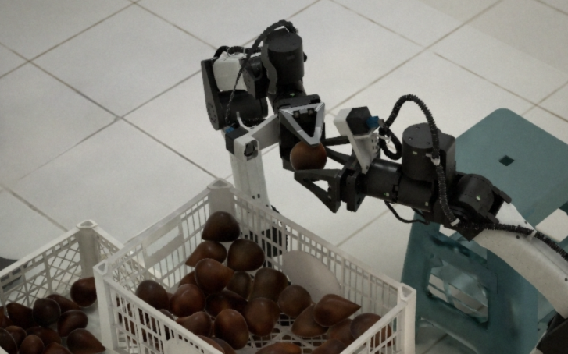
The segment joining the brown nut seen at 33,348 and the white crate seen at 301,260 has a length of 0.61 m.
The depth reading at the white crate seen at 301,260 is 2.67 m.
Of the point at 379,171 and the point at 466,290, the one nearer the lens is the point at 379,171.
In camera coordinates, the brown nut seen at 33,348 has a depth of 3.05 m.
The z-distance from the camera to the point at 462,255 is 2.90 m.
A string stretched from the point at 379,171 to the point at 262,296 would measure 0.29 m.
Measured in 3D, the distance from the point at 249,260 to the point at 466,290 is 0.49 m.
